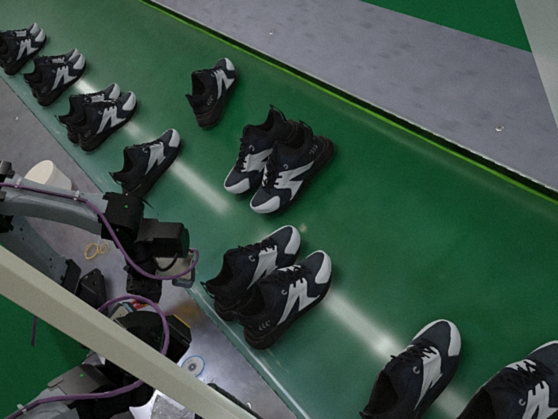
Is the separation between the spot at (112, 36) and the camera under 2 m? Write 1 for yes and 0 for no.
0
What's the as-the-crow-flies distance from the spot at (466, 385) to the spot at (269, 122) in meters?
0.76 m
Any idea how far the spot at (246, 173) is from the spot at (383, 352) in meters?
0.55 m
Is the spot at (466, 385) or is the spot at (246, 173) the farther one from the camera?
The spot at (246, 173)
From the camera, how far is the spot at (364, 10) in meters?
1.67 m
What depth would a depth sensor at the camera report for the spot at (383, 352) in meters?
1.13 m
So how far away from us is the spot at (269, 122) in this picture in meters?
1.54 m
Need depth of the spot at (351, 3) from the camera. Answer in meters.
1.72 m
